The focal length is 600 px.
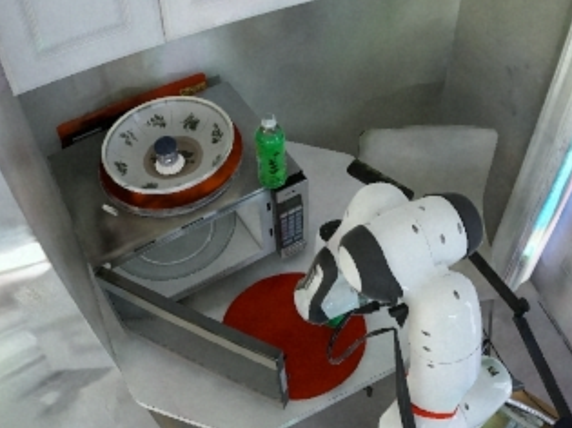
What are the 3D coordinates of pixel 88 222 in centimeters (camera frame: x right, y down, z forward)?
(-47.8, 1.9, 140.1)

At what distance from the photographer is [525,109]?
181.5cm

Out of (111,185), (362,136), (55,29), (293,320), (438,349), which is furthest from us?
(362,136)

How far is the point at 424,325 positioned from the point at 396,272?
0.083 metres

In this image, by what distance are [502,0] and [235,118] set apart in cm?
91.1

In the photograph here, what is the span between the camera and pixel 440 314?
0.773 meters

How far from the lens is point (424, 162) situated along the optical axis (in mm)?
1991

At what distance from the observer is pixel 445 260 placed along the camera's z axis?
2.679 ft

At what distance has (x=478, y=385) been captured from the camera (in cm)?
93.4

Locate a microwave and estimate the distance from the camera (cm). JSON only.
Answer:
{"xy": [207, 350], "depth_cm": 130.5}

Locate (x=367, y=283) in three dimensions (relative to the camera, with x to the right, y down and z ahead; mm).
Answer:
(109, 94, 796)

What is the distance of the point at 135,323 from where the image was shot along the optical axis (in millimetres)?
1418

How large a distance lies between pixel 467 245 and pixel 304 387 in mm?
746

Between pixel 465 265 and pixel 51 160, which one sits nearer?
pixel 51 160

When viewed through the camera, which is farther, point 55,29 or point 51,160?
point 51,160

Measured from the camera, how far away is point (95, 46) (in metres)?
1.122

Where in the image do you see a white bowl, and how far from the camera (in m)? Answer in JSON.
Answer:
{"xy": [197, 118], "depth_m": 1.548}

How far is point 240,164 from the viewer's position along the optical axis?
1.490 meters

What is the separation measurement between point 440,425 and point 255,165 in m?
0.821
